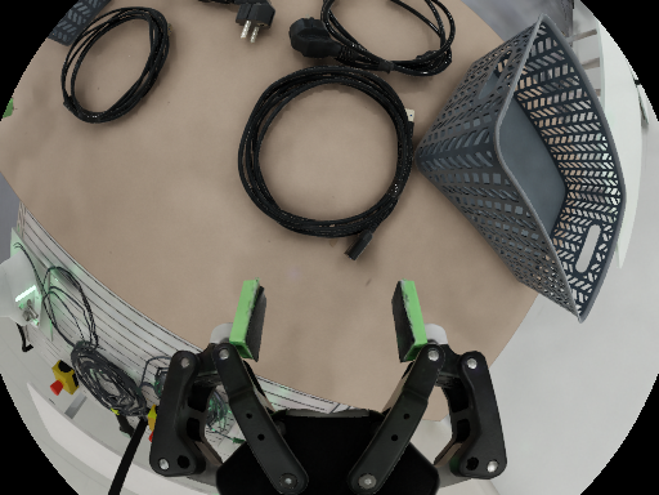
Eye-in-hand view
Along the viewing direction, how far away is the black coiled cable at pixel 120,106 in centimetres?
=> Around 15.8 centimeters
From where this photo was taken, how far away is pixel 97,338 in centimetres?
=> Around 35.1 centimeters
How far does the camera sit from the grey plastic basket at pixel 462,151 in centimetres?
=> Around 14.8 centimeters
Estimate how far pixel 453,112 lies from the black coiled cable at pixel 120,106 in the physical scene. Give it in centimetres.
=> Around 34.1 centimeters
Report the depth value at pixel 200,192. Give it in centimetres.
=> Around 20.9 centimeters
